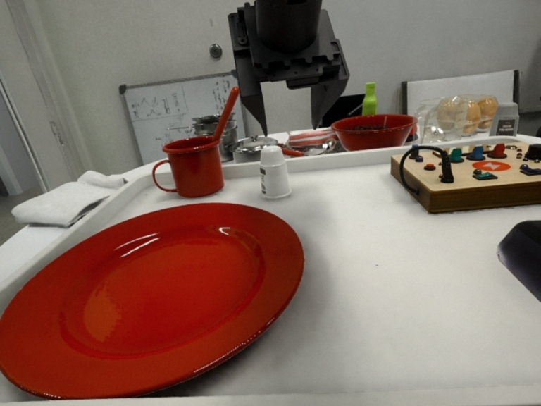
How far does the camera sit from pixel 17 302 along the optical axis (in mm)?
270

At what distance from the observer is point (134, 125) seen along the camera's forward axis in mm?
1632

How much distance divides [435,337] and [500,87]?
1507 mm

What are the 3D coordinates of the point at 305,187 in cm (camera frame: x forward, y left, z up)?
(49.3, -5.4, 2.4)

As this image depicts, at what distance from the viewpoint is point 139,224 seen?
15.23 inches

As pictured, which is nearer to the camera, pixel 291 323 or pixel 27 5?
pixel 291 323

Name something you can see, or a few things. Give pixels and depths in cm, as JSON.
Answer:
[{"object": "red mug", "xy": [194, 180], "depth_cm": 48.5}, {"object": "red plate", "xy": [87, 307], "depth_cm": 28.6}, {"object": "white shaker", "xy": [277, 188], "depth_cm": 45.4}, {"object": "green bottle", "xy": [368, 106], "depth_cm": 71.2}, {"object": "black cable plug", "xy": [448, 167], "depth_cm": 36.3}]

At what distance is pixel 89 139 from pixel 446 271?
1.848 m

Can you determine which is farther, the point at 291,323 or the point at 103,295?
the point at 103,295

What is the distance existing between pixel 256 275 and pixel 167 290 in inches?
3.20

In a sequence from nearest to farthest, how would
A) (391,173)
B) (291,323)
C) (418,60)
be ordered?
(291,323)
(391,173)
(418,60)

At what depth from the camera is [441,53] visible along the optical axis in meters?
1.375

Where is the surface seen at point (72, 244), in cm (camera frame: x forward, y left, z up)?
(37.7, 23.4, -4.9)

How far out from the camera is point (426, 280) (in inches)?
10.59

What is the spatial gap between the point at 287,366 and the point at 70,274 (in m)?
0.234

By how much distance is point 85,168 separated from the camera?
1.771 meters

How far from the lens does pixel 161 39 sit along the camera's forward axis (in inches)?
57.69

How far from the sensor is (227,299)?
10.73 inches
